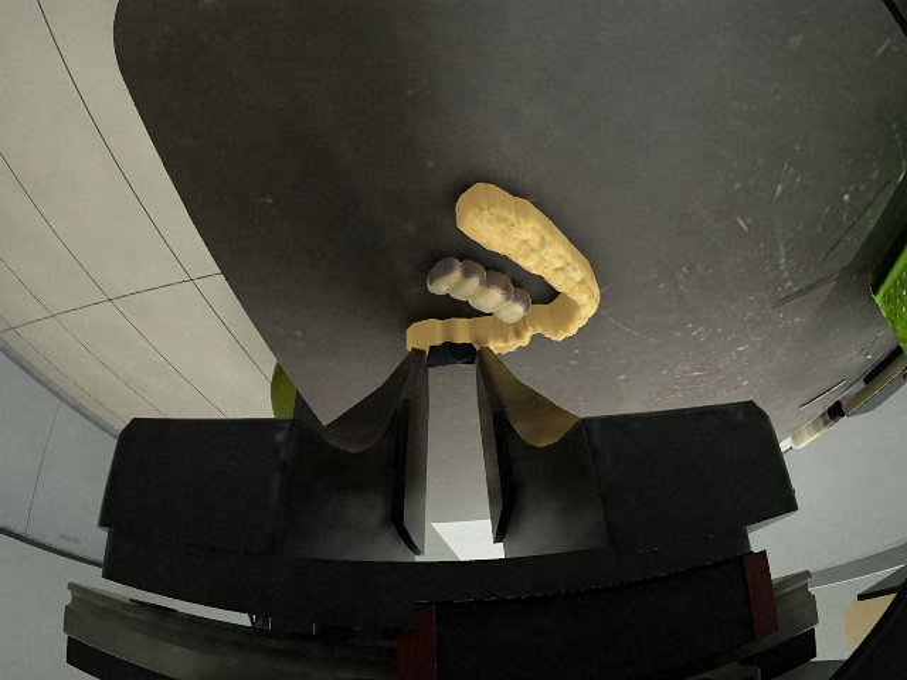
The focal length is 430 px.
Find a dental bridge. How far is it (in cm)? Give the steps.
Pixel: (492, 299)
Edges: (473, 305), (487, 270)
Size in pixels = √((487 - 473)² + (305 - 270)²) = 38 px
Actual size ≈ 1.2 cm
Distance from the camera = focal length × actual size / size in pixels = 430 × 1.2 / 38 = 13.6 cm
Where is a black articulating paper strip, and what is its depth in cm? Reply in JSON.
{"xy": [464, 353], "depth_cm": 14.5}
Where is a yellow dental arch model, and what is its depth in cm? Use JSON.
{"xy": [536, 235], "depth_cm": 10.7}
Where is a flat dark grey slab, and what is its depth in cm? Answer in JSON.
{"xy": [897, 374], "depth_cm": 19.3}
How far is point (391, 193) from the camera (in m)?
0.11
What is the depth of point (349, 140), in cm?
9.3
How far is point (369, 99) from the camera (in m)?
0.09
